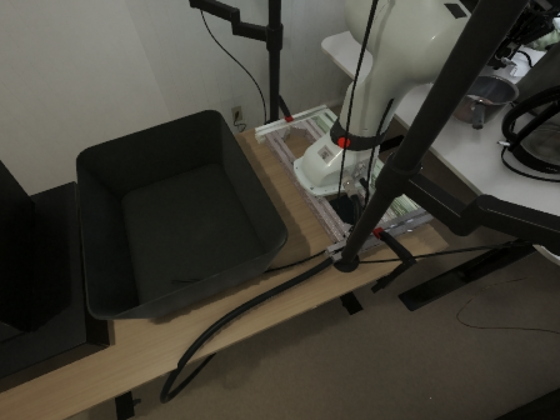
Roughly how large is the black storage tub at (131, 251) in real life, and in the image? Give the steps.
Actual size ≈ 39.3 cm
Edge pixels: (82, 245), (263, 187)
Size in pixels = √((263 − 82)² + (245 − 187)²) = 190 px
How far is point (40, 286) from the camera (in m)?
0.549
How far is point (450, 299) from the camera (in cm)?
123.8
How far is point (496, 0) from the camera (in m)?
0.183
